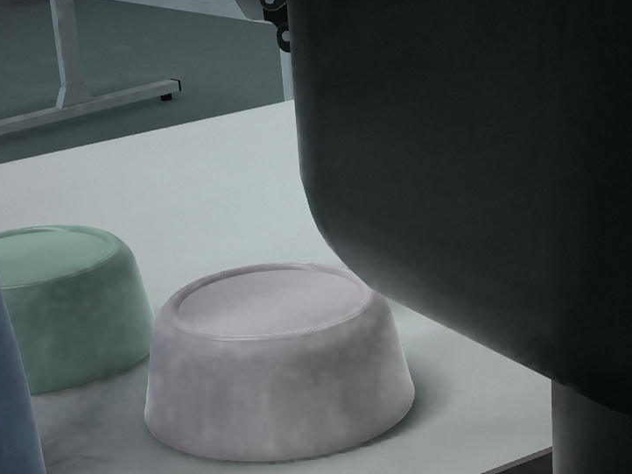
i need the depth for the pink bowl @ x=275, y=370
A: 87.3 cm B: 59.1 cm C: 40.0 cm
B
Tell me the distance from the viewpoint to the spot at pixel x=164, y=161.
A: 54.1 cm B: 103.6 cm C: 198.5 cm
B
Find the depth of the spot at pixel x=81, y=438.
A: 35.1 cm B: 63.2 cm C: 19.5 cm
B
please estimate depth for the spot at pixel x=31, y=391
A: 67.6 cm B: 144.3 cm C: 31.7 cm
A
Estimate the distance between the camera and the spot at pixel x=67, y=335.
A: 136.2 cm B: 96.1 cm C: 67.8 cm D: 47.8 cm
C
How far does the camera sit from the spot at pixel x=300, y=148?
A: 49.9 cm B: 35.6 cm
B
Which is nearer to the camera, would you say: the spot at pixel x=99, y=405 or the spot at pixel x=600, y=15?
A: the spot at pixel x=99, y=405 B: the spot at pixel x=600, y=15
B
